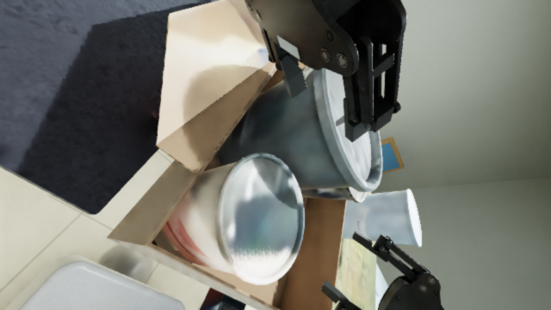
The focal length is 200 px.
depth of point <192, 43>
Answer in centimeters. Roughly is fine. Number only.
25
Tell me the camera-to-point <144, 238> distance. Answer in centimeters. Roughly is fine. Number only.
16
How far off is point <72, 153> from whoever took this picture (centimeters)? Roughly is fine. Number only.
21
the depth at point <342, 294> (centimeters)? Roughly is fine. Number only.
22
